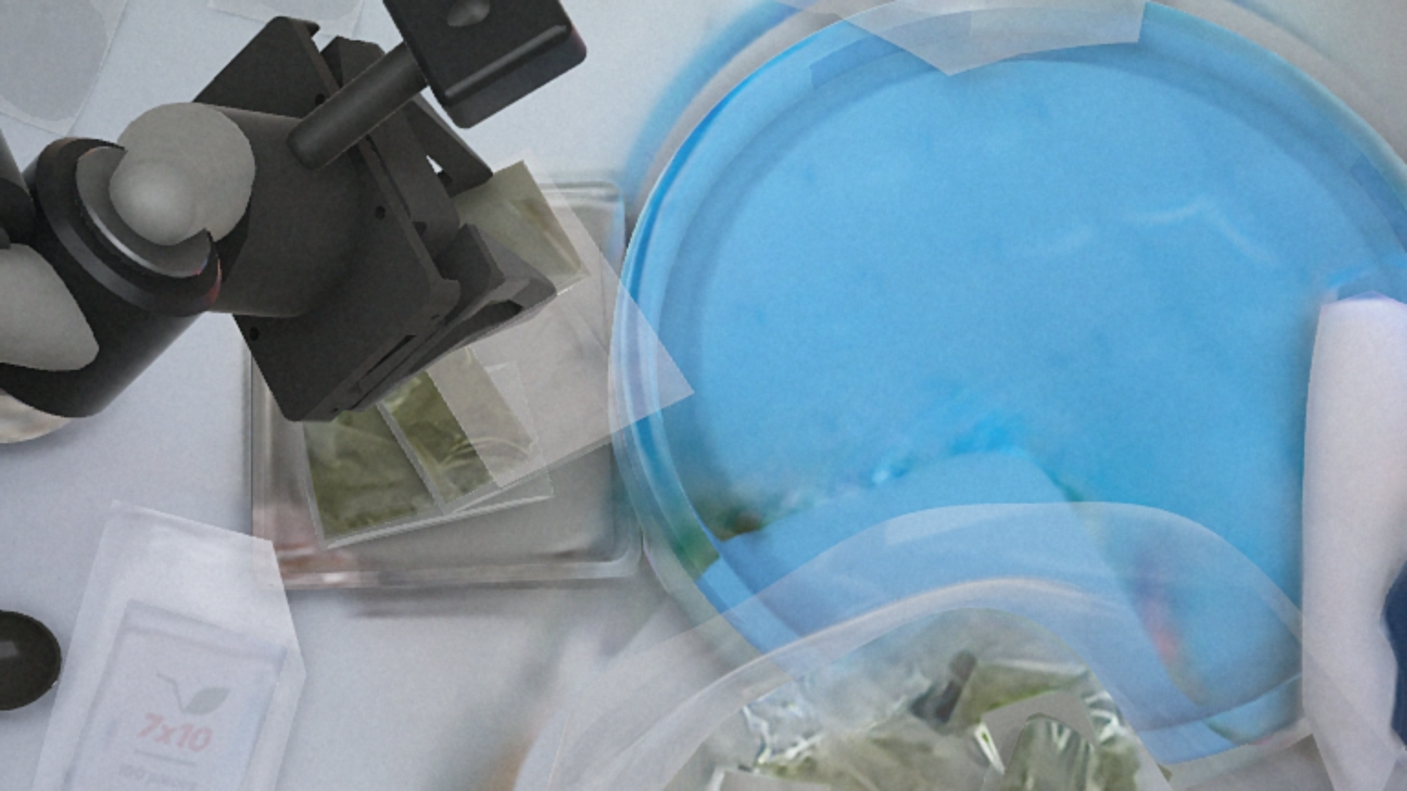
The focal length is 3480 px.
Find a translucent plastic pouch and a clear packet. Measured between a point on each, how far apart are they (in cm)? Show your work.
Translucent plastic pouch: pixel (169, 661), depth ≈ 126.0 cm
Clear packet: pixel (574, 354), depth ≈ 104.2 cm
Gap across the image ≈ 18.9 cm
Depth gap = 126.0 - 104.2 = 21.8 cm
Straight-line distance = √(gap across the image² + depth gap²) = √(18.9² + 21.8²) = 28.9 cm
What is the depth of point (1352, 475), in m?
1.271
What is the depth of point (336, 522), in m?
1.285
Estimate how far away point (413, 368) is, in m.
1.021
